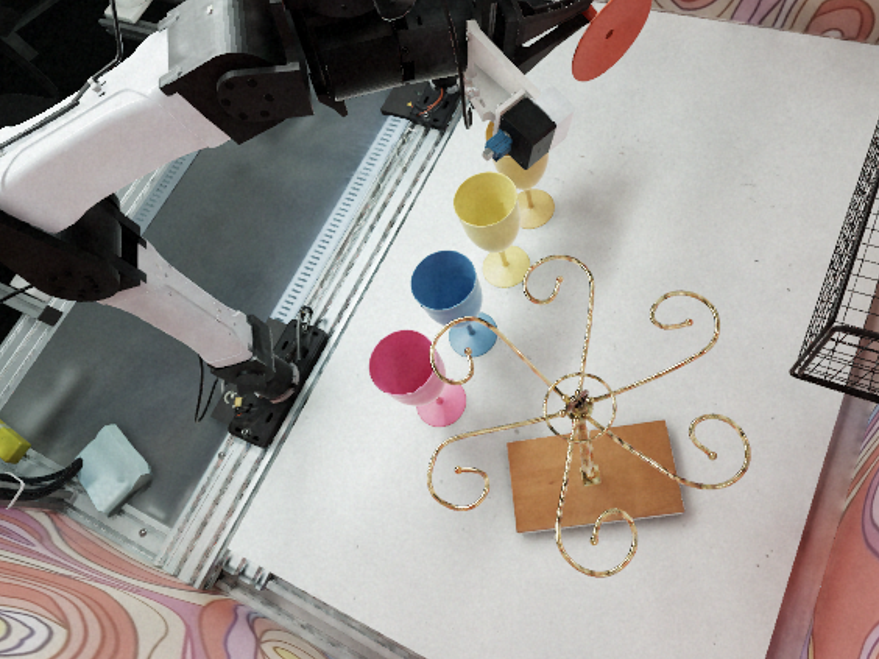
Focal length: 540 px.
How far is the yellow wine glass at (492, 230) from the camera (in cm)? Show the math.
Real size ≈ 7.0 cm
Opposite edges: (467, 235), (520, 225)
Size in pixels = √((520 - 467)² + (235 - 225)²) = 54 px
Depth = focal length · real size / size in pixels = 540 · 7.0 / 54 = 70.0 cm
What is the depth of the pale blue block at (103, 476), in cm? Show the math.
Real size ≈ 9.4 cm
Opposite edges: (87, 493), (133, 447)
Size in pixels = √((133 - 87)² + (493 - 447)²) = 65 px
Depth = focal length · real size / size in pixels = 540 · 9.4 / 65 = 78.1 cm
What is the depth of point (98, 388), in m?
0.897
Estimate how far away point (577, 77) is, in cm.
42.2
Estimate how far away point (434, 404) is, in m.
0.779
